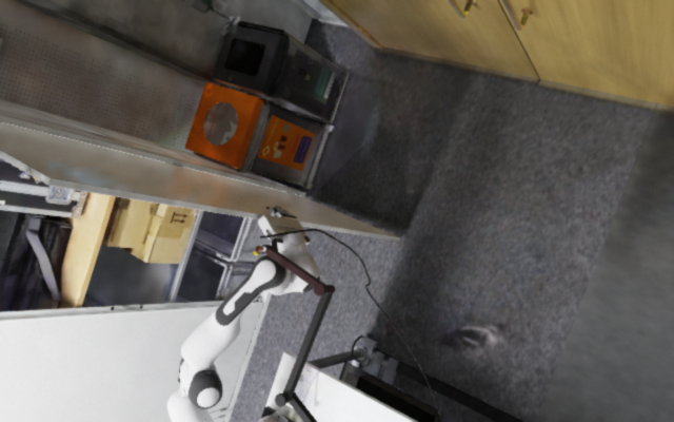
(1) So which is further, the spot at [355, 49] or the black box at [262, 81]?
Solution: the spot at [355, 49]
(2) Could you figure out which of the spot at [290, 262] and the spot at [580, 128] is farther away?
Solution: the spot at [580, 128]
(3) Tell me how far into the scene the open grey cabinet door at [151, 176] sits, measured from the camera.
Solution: 1.73 meters
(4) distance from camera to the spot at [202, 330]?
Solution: 1.72 meters
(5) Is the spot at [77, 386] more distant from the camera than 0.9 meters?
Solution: yes
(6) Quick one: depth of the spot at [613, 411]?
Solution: 2.36 meters
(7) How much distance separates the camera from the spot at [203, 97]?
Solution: 2.70 meters
